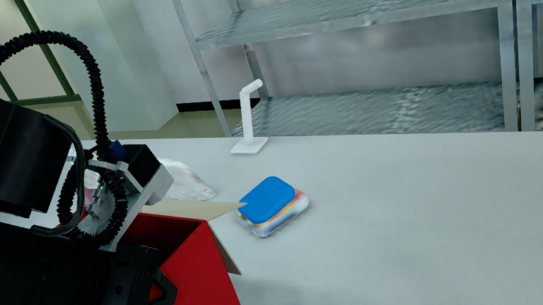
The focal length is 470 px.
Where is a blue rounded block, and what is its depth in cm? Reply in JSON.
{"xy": [259, 210], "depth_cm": 83.7}
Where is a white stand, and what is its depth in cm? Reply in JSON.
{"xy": [244, 142], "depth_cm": 114.3}
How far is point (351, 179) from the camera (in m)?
0.909
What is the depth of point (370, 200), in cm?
83.6
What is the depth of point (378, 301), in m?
0.644
